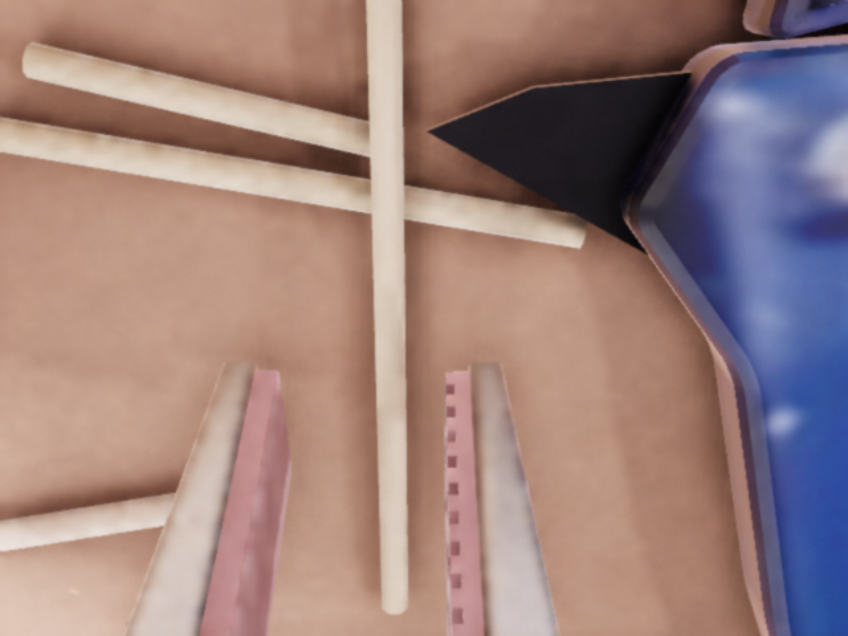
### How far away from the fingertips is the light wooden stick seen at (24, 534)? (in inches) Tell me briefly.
Roughly 2.5 inches.

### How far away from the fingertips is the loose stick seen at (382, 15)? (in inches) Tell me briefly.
Roughly 2.1 inches.

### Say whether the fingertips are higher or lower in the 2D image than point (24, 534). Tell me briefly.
The fingertips are higher in the 2D image.

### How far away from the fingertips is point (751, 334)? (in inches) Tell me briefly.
Roughly 2.1 inches.

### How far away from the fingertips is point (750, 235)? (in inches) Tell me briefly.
Roughly 2.2 inches.

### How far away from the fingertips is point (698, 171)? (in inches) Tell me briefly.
Roughly 2.1 inches.

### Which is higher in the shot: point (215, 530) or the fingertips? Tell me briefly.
The fingertips are higher in the shot.

